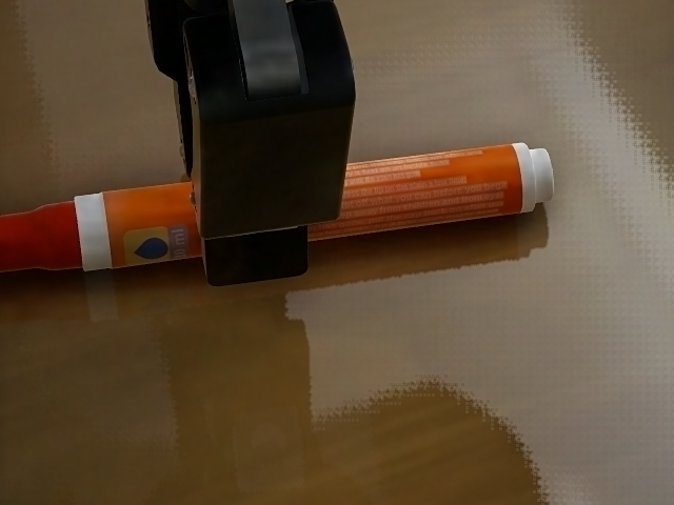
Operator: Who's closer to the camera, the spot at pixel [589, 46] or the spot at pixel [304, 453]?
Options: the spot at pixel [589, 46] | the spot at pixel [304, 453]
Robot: the spot at pixel [304, 453]
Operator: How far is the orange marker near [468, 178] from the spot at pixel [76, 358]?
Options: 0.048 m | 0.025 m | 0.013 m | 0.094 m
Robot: 0.094 m
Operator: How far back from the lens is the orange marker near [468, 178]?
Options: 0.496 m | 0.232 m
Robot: 0.496 m
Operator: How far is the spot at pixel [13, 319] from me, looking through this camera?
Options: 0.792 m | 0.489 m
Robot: 0.489 m
